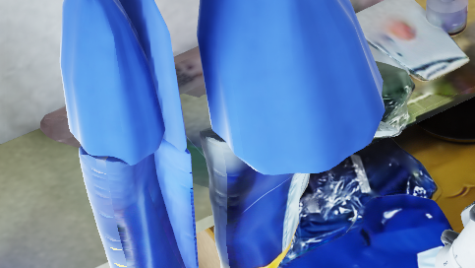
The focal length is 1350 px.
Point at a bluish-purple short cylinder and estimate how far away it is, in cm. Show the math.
Pixel: (445, 11)
Endpoints: (426, 13), (467, 13)
Size in pixels = 467 - 426 = 41 px
Actual size ~ 7.9 cm
Distance from the camera = focal length * actual size / size in pixels = 1350 * 7.9 / 41 = 260.1 cm
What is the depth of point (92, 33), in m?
1.71
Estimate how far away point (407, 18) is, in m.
2.60
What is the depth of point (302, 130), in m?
1.81
